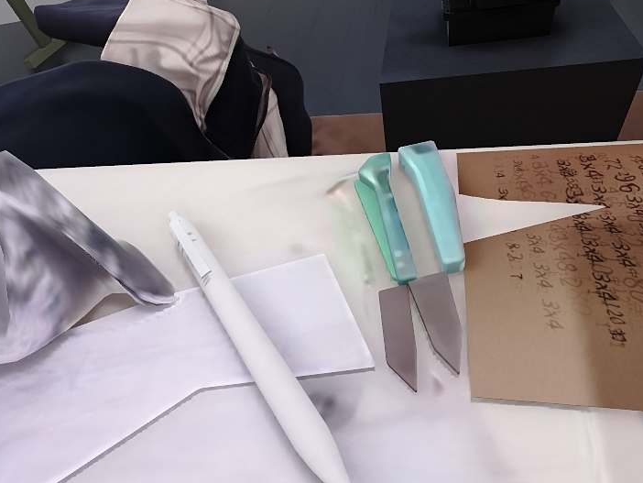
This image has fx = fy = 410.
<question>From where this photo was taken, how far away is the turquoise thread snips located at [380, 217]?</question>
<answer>6.4 in</answer>
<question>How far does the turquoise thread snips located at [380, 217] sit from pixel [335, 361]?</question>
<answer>2.5 in</answer>
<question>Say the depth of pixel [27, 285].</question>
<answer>5.4 in</answer>
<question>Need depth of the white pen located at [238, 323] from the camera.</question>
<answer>5.2 in</answer>
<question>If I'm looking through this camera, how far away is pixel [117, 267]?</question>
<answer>5.8 in</answer>
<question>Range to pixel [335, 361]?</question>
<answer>5.0 in</answer>
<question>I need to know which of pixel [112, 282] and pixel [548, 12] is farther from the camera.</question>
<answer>Pixel [548, 12]</answer>
